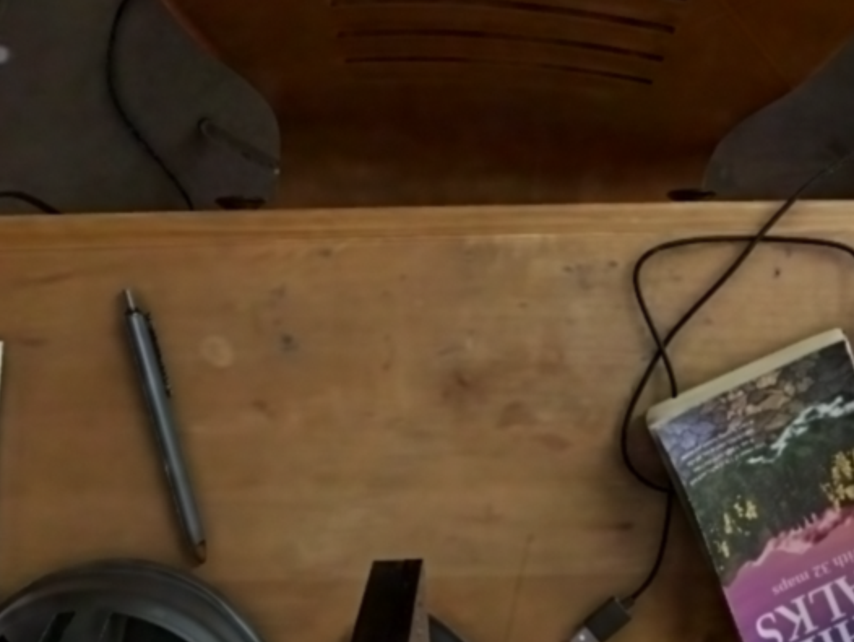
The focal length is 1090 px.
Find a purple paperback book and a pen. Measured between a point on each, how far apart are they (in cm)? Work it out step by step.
Purple paperback book: pixel (827, 512), depth ≈ 55.4 cm
Pen: pixel (142, 332), depth ≈ 54.4 cm
Difference in the image plane ≈ 35.7 cm
Depth difference = 55.4 − 54.4 = 1.0 cm
Total distance = √(difference in the image plane² + depth difference²) = √(35.7² + 1.0²) = 35.7 cm
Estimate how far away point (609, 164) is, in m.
0.87
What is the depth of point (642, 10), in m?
0.64
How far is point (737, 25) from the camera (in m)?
0.63
